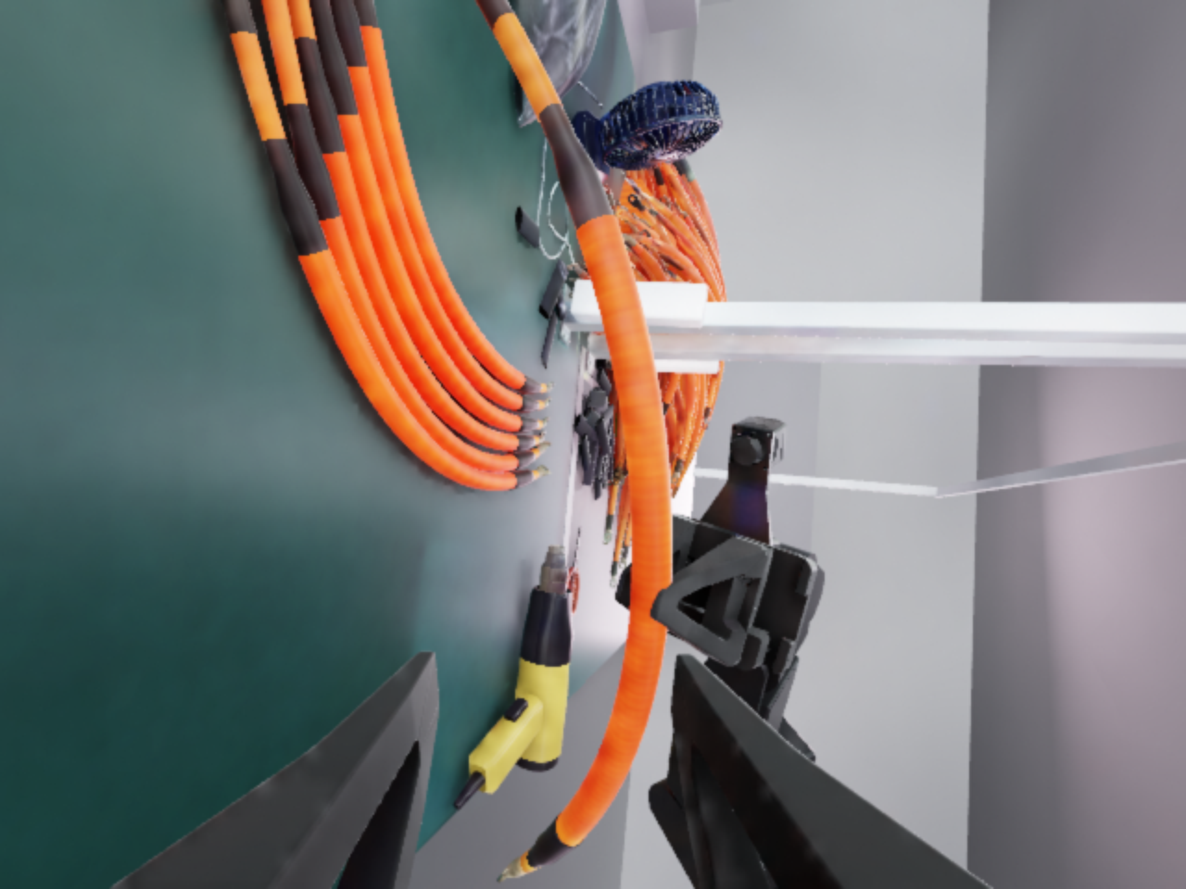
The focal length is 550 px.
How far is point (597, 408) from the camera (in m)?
0.95
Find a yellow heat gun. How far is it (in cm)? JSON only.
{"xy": [545, 706], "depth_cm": 67.8}
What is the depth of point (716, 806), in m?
0.09
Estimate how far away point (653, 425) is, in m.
0.24
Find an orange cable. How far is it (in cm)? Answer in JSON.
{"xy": [645, 575], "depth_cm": 25.5}
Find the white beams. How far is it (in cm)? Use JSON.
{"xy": [992, 330], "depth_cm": 61.9}
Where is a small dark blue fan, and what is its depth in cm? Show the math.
Position in the image: (675, 117)
Endpoints: (636, 90), (664, 162)
Span in pixels = √((664 - 636)² + (162 - 90)²) = 77 px
Real span ≈ 10.3 cm
Distance = focal length × real span / span in pixels = 550 × 10.3 / 77 = 73.6 cm
